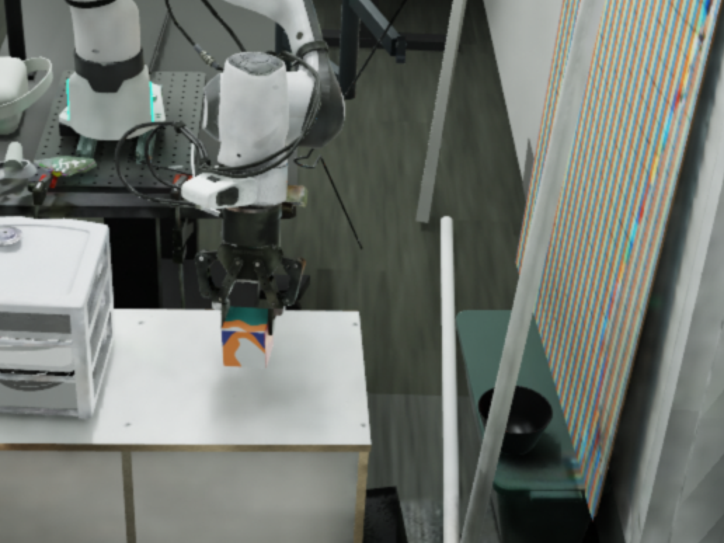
Going straight from the silver metal pulley at pixel x=3, y=235 to the cube at pixel x=251, y=324 covers 0.34 meters.
Going straight from the point at x=208, y=507 to the point at x=101, y=469 covers 0.15 meters.
Going straight from the point at x=623, y=141 to the point at x=554, y=237 covers 0.51 meters.
Going straight from the point at x=372, y=320 to the point at x=382, y=334 covers 0.06 meters.
Comparing how far the silver metal pulley at pixel x=3, y=235 and the point at x=382, y=334 are from the camera, the nearer is the silver metal pulley at pixel x=3, y=235.
The cube at pixel x=251, y=324 has a depth from the camera of 1.77 meters.
The photo places the point at x=208, y=507 at a depth of 1.79 meters.
